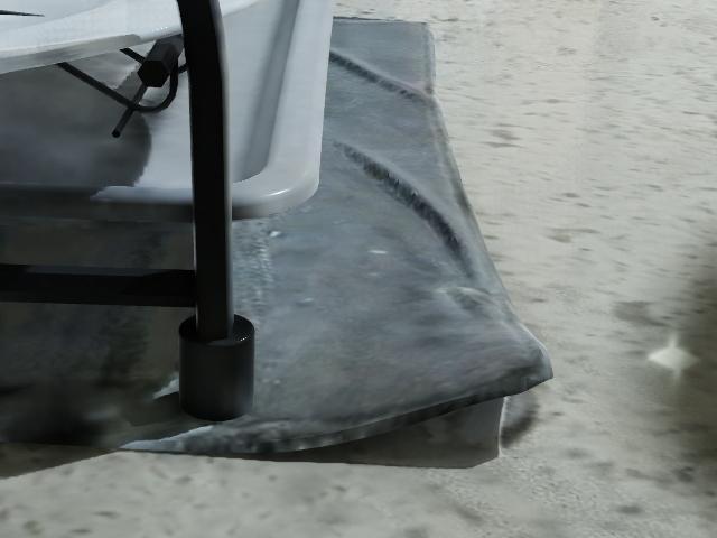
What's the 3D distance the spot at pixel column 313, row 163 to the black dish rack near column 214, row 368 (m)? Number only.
0.064
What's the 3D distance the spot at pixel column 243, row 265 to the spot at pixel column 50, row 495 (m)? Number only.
0.126
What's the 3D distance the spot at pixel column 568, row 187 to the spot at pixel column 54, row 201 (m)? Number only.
0.226
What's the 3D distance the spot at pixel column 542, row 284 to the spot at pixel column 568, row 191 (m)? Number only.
0.085
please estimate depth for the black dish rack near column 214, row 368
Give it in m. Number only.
0.303
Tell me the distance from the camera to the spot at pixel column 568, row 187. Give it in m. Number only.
0.474
